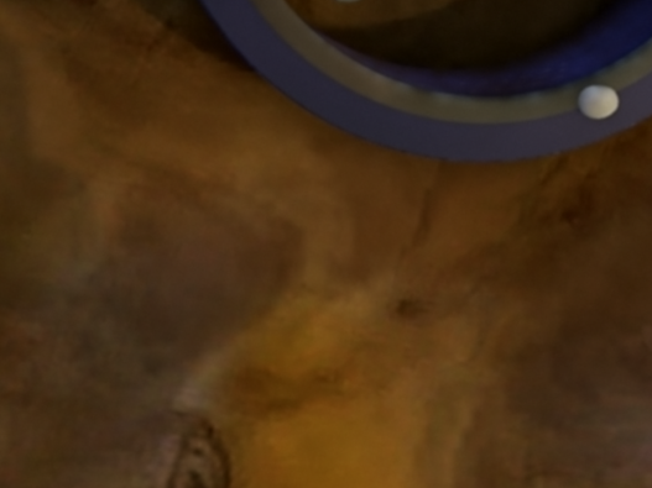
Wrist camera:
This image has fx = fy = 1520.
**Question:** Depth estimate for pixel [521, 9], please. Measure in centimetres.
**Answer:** ~23.9 centimetres.

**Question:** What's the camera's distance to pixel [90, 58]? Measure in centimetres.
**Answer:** ~23.1 centimetres.

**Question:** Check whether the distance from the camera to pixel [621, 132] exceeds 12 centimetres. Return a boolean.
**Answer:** True

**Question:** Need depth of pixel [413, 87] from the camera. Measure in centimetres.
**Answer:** ~21.2 centimetres.

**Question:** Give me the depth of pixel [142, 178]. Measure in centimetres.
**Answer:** ~23.4 centimetres.

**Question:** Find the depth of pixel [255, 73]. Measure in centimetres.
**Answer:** ~23.5 centimetres.

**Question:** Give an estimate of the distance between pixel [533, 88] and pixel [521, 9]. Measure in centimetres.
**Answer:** ~2.6 centimetres.

